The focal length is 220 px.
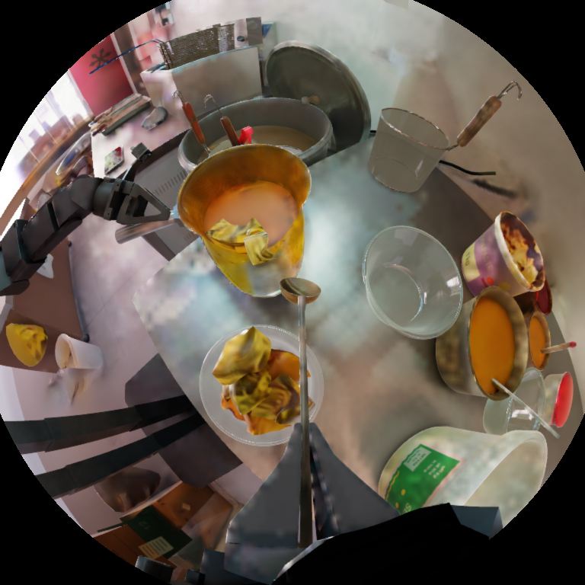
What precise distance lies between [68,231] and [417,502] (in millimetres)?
658

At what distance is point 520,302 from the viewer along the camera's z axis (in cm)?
28.9

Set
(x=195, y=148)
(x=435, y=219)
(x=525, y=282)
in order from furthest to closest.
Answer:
1. (x=195, y=148)
2. (x=435, y=219)
3. (x=525, y=282)

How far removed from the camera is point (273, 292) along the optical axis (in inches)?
9.42

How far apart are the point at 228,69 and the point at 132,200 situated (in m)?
0.641

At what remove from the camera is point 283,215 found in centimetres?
36.8

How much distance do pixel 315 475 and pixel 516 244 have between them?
533 millimetres

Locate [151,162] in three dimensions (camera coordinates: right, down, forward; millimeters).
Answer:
(-480, -441, 539)

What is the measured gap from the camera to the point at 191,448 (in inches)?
27.39

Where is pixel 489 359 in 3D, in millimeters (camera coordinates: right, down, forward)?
(306, 104, 230)

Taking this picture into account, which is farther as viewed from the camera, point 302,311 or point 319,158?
point 319,158

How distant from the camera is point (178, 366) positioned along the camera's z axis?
0.977 ft

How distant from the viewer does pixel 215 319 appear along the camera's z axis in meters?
0.322

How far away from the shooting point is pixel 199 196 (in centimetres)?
34.6

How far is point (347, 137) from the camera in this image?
22.64 inches

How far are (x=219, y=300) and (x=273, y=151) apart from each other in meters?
0.276

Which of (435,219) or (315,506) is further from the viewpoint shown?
(435,219)
